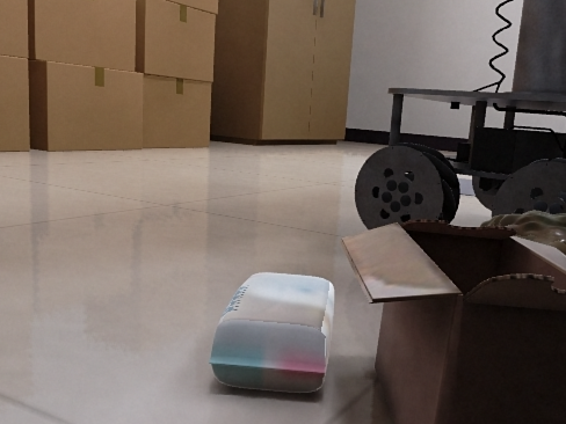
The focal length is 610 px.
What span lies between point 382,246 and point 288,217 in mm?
930

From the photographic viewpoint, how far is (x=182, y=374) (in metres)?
0.56

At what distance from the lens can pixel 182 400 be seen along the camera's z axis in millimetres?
507

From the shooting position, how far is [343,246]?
20.99 inches

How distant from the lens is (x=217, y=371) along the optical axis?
0.52m

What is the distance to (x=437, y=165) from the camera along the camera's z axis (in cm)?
103.4

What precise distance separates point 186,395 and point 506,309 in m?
0.28

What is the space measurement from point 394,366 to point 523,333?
0.519ft

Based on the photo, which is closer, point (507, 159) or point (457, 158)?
point (507, 159)

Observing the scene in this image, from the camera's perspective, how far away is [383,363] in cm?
54.3

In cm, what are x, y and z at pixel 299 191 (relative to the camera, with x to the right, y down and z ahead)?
(5.3, -6.1, 187.3)

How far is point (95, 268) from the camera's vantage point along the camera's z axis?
0.89 m

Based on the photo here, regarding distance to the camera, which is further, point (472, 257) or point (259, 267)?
point (259, 267)

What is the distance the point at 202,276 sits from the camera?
0.88 m

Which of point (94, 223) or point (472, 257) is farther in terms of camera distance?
point (94, 223)

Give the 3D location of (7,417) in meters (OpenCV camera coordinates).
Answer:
(-0.205, 0.154, 0.470)

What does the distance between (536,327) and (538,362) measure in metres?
0.02

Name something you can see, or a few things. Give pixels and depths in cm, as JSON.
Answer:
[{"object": "white pack", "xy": [295, 322], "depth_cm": 51.6}, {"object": "open brown carton", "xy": [474, 415], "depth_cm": 36.7}]
